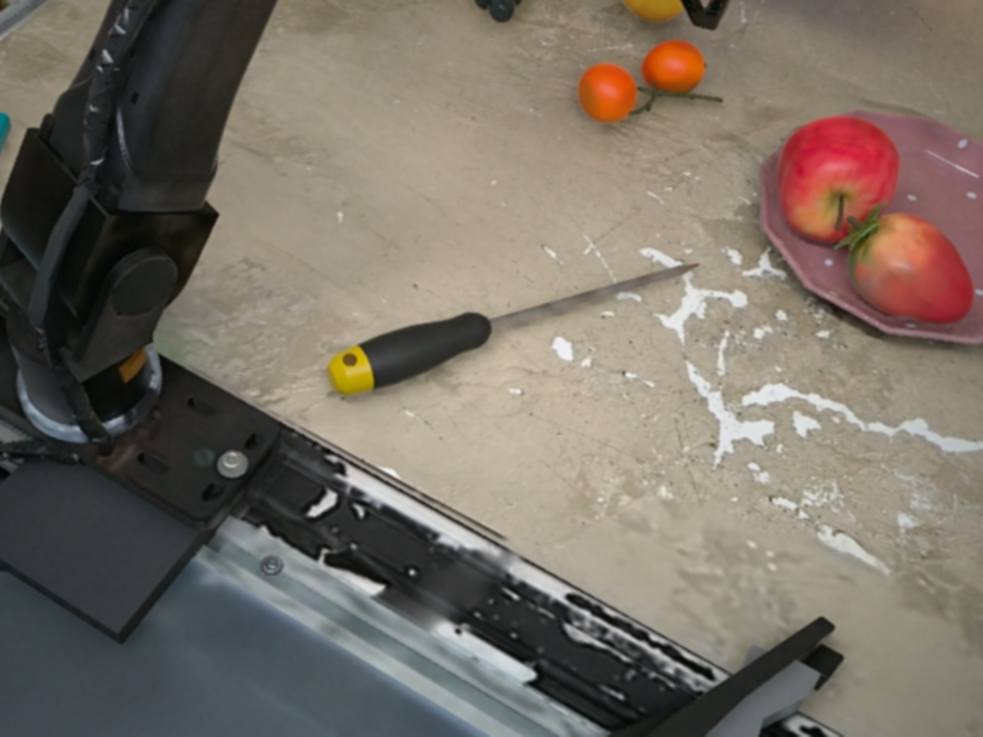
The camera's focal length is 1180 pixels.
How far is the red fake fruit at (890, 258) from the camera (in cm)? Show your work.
True size ≈ 8.0 cm
Opposite edges: (844, 237), (974, 298)
Size in pixels = √((974 - 844)² + (298 - 237)²) = 144 px
Distance from the camera = focal length · true size / size in pixels = 1180 · 8.0 / 144 = 65.6 cm
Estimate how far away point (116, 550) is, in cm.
57.0
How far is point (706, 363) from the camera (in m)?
0.68
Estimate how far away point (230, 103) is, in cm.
51.0
